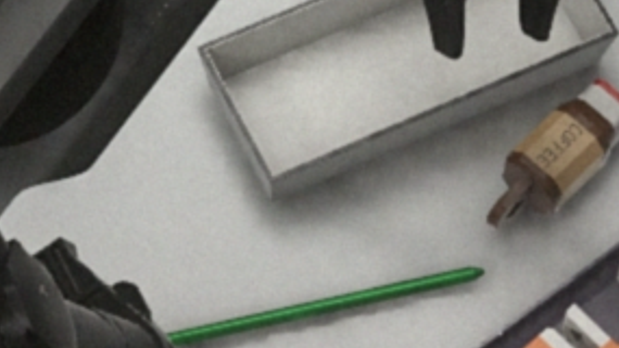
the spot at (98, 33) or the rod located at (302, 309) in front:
The rod located at (302, 309).
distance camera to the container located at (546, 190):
2.0 meters.
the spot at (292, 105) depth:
2.0 meters.
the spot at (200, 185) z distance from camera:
2.0 meters.
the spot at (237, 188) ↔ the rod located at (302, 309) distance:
0.1 meters.
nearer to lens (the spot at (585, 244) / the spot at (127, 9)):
The spot at (585, 244).
